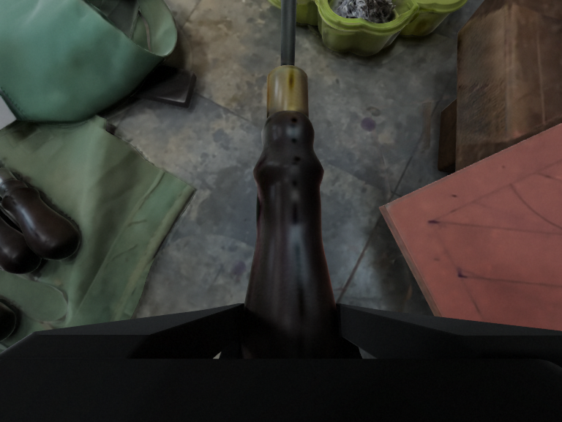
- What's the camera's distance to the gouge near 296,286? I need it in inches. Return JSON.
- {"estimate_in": 3.6}
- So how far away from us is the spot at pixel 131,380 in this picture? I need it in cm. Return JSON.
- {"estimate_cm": 3.0}
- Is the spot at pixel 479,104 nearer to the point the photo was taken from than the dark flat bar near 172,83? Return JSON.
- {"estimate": true}
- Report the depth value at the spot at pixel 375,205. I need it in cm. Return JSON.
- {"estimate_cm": 32.3}
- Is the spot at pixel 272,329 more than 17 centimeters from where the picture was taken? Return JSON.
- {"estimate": false}
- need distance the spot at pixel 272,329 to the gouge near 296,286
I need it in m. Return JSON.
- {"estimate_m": 0.015}
